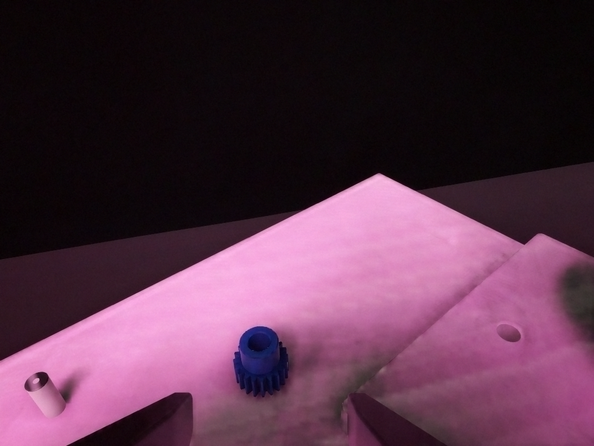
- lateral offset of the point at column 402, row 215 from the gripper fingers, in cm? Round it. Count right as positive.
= 7
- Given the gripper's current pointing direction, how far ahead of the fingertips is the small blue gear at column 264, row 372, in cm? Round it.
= 6
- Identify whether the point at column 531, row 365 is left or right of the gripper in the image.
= right
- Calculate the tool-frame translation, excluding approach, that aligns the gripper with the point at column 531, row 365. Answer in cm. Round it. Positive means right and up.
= (10, -1)
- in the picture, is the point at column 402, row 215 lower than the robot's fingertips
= no
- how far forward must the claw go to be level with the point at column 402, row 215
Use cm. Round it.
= 16
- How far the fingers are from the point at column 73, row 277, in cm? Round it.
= 17
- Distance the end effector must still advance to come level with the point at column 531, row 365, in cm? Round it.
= 5
